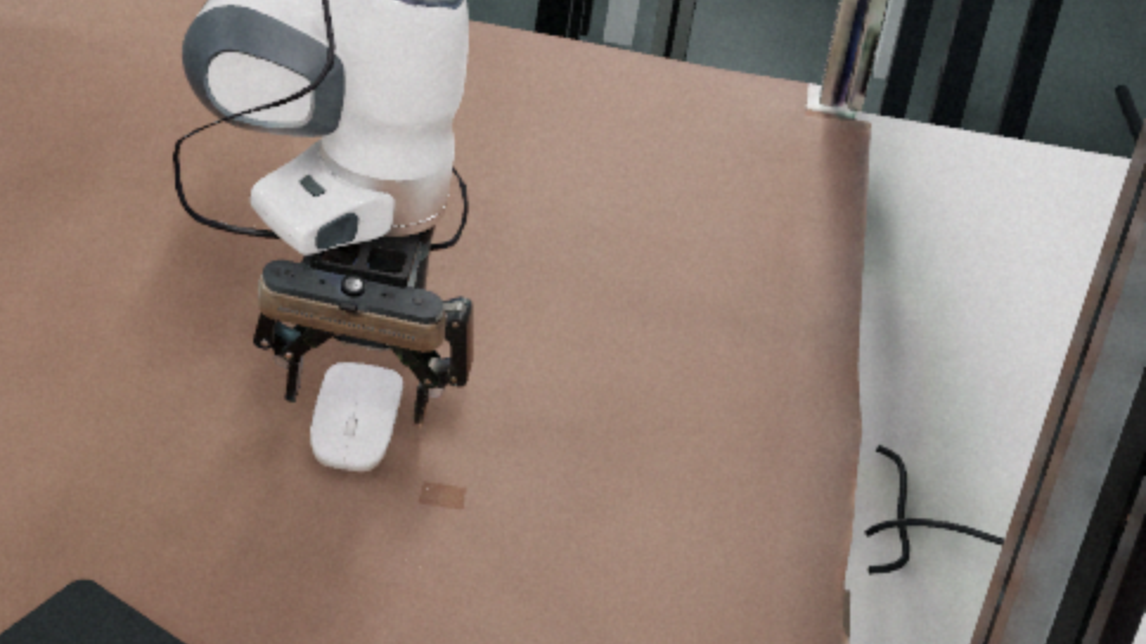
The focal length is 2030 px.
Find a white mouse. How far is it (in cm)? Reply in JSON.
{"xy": [353, 417], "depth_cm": 143.2}
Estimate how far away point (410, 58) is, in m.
1.250
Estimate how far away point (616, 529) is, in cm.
139.1
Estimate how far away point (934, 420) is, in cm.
154.6
